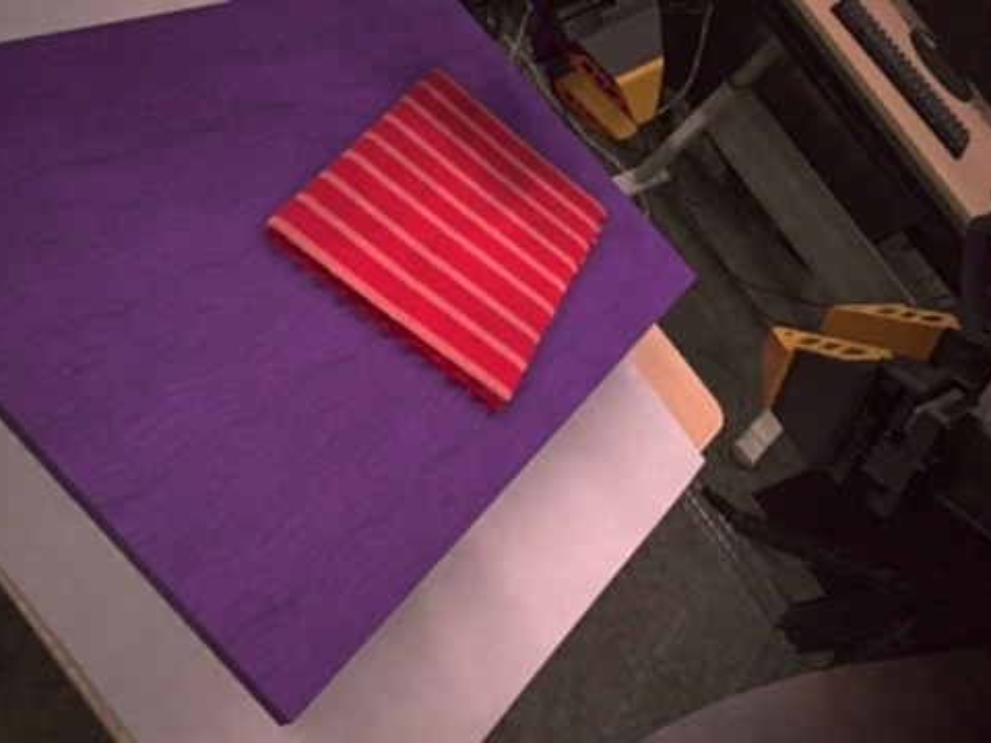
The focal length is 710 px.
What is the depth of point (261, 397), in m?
0.364
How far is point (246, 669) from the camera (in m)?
0.307
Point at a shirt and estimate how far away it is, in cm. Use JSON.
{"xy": [469, 285], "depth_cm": 45.1}
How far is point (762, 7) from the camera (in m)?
1.076
